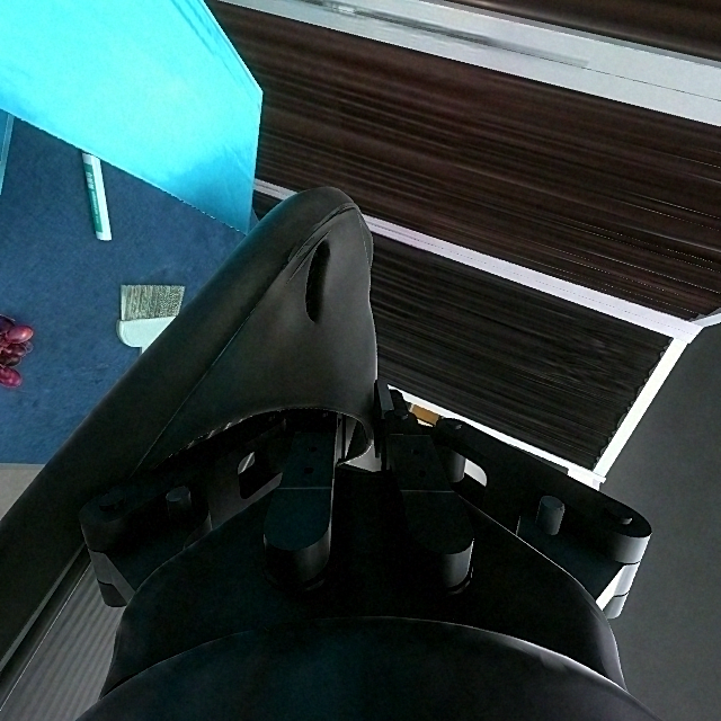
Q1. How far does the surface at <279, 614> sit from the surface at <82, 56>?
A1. about 0.170 metres

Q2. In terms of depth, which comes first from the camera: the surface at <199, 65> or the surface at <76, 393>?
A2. the surface at <199, 65>

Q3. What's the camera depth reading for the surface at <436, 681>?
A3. about 0.022 metres

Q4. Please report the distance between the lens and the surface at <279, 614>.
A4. about 0.050 metres

